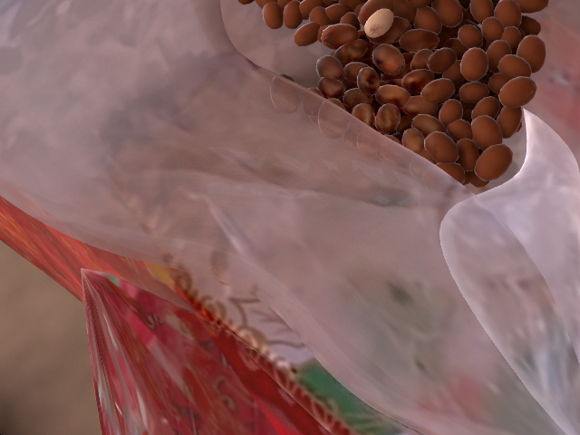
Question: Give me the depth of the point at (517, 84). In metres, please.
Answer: 0.235 m

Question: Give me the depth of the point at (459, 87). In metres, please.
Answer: 0.246 m

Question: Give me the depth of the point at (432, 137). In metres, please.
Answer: 0.232 m

